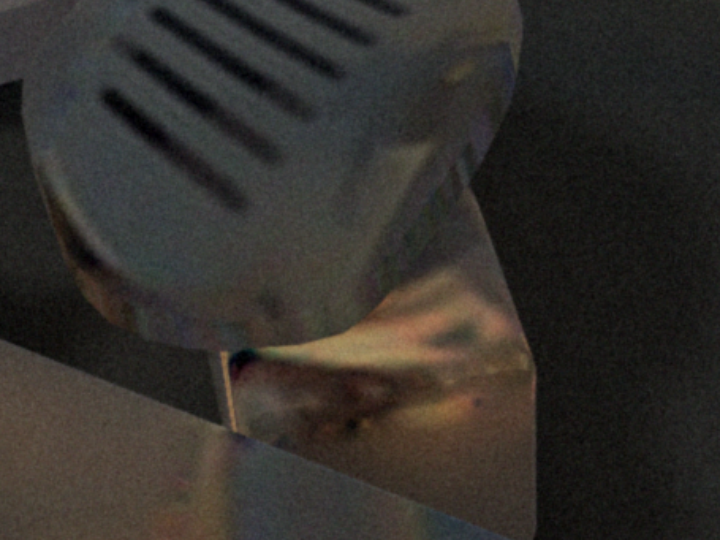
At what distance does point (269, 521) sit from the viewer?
27.2 cm

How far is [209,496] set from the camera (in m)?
0.275

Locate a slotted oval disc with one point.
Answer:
(328, 40)

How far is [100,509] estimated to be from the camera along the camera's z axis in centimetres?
27.5

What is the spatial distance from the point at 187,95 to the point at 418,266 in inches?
1.39

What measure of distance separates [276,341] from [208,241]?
15mm

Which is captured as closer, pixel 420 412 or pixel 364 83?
pixel 420 412

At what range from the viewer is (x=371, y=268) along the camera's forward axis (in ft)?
0.969

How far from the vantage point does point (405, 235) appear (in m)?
0.298

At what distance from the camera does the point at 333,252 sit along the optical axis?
0.977 ft

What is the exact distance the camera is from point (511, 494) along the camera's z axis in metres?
0.299

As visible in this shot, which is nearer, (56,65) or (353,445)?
(353,445)

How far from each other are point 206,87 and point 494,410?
5.4 centimetres

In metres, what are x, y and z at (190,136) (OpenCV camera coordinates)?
(-0.018, -0.014, 0.313)

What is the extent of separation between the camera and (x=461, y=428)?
291mm

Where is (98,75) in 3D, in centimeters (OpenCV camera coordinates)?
(-2.9, -2.2, 32.1)
